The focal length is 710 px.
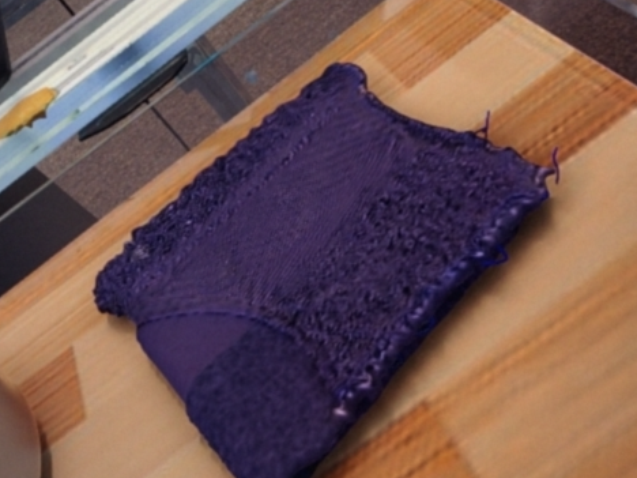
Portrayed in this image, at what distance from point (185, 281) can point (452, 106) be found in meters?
0.092

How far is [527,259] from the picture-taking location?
0.163 meters

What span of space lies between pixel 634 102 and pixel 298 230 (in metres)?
0.092

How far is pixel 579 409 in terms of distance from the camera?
0.138 m

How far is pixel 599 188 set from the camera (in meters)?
0.164

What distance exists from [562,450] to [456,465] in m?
0.021

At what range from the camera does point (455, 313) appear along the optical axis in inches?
6.45

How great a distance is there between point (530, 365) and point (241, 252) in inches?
3.43

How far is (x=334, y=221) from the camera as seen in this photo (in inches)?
7.42

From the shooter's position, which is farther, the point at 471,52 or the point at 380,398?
the point at 471,52

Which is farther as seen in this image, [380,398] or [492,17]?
[492,17]

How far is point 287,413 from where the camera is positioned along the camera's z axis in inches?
6.19

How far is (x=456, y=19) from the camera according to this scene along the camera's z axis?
0.224m

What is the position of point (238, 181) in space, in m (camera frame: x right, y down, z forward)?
(-0.024, -0.017, 0.217)

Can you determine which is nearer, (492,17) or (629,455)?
(629,455)

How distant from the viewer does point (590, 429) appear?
0.443ft

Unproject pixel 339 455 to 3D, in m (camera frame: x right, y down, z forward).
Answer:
(0.005, 0.048, 0.158)

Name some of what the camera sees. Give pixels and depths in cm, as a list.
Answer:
- purple towel (275,301): 18.2 cm
